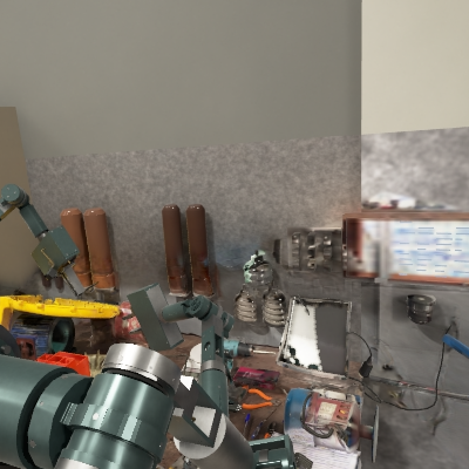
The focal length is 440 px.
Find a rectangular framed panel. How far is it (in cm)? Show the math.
Position in the image: (303, 347)
Opposite edges: (311, 374), (317, 299)
Span in the image = √((317 - 311)² + (374 - 299)²) = 75 px
Actual span ≈ 22.4 cm
Depth = focal length · actual span / span in the image = 440 · 22.4 / 75 = 131.4 cm
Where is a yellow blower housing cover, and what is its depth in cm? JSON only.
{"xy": [93, 312], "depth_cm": 139.6}
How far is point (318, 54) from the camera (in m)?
1.208
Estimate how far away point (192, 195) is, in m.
1.474
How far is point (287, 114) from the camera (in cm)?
128.1
